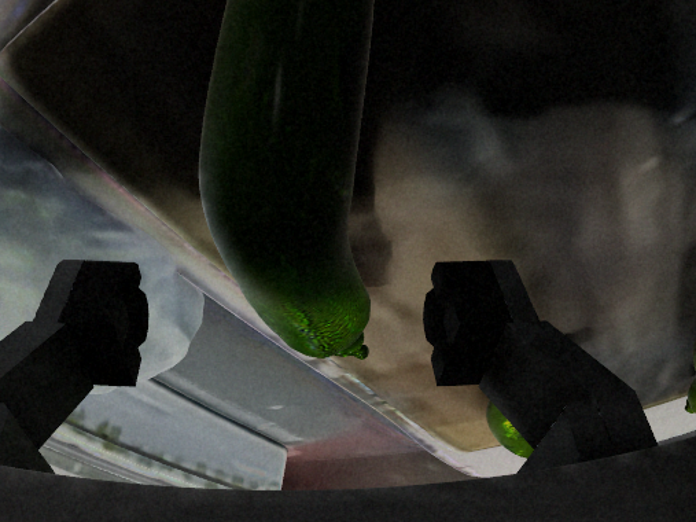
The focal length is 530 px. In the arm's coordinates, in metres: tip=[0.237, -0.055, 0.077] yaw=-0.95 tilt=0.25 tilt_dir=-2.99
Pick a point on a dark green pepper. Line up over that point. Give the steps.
Dark green pepper: pixel (283, 241)
Going straight down, the gripper lands at: (294, 218)
Offset right in the picture ≈ -0.002 m
Offset up in the picture ≈ -0.006 m
Picture right, in the arm's axes = (cos(yaw), sin(yaw)) = (cos(-0.95), sin(-0.95)) = (0.582, -0.813)
Picture up, in the arm's axes = (-sin(yaw), cos(yaw)) = (0.813, 0.582)
Move = offset right * picture right + offset up * picture up = -0.002 * (0.582, -0.813) + (-0.006) * (0.813, 0.582) = (-0.006, -0.002) m
New position = tip + move = (0.237, -0.055) + (-0.006, -0.002) = (0.231, -0.057) m
Distance to move = sqrt((-0.006)^2 + (-0.002)^2) = 0.006 m
Lined up before the move (within 0.02 m)? 0.006 < 0.02, so yes
